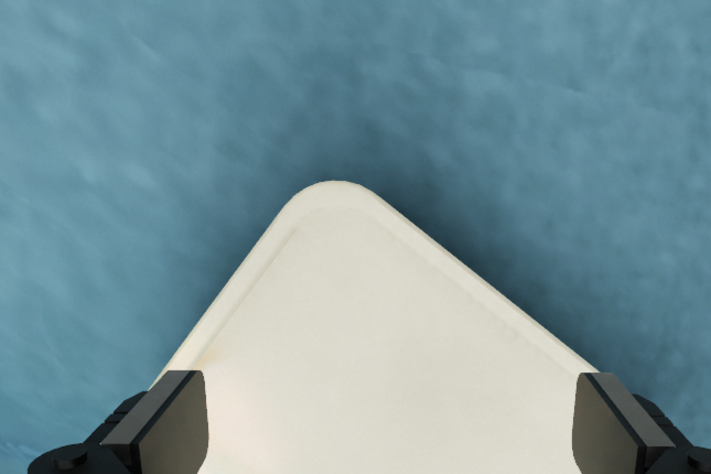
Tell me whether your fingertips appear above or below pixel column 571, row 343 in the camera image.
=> below
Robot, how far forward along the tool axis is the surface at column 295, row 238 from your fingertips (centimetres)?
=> 7.4cm
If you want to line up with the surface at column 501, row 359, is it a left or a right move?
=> right
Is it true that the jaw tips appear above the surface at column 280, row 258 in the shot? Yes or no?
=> no
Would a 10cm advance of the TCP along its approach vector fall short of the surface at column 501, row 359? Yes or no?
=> no
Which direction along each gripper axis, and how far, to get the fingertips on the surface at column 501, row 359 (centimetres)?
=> 3.9cm right, 1.9cm down and 7.5cm forward
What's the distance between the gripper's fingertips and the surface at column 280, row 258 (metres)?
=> 0.086m
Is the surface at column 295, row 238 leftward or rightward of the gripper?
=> left
